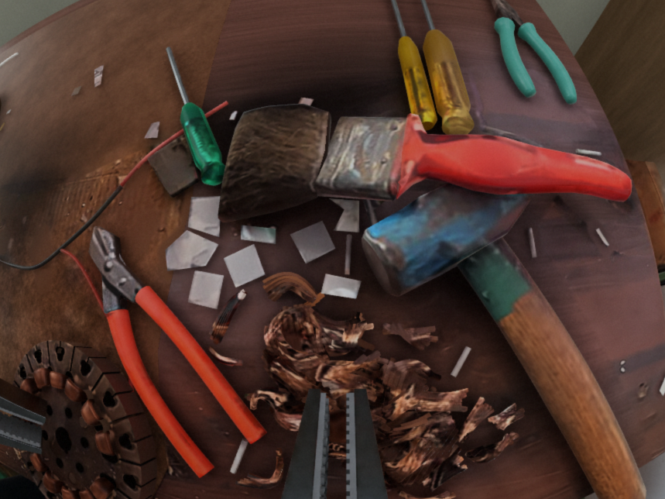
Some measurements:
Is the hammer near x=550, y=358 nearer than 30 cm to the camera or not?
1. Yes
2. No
1. Yes
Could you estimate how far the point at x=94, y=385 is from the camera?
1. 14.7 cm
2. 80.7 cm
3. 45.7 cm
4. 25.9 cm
1. 14.7 cm
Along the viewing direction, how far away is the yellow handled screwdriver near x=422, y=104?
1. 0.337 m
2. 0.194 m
2. 0.194 m
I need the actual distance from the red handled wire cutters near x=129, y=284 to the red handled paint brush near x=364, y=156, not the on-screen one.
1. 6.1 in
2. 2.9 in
1. 6.1 in
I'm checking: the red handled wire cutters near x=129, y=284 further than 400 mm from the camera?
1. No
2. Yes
1. No
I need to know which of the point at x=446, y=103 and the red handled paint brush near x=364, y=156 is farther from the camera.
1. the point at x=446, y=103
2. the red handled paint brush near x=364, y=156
1. the point at x=446, y=103
